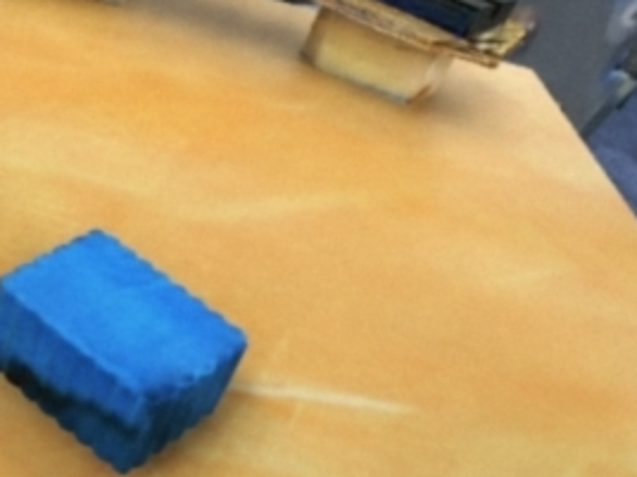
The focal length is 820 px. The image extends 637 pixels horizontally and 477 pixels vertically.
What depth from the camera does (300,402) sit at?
10.67 inches

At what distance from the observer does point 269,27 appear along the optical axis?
544 mm

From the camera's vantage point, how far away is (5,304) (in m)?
0.216

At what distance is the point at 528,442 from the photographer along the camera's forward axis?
0.982 feet

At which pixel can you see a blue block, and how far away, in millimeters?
(143, 366), 212 millimeters

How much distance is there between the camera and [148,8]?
50.3 cm

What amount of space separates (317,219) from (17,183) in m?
0.132

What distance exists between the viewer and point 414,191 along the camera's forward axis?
0.425 meters

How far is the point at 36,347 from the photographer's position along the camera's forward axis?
0.706 ft

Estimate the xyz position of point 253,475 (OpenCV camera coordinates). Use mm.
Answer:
(-20, 70, 238)

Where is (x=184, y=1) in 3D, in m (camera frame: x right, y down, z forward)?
(-0.089, -0.153, 0.532)

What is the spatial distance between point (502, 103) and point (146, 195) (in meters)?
0.304

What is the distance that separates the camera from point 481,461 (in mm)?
282
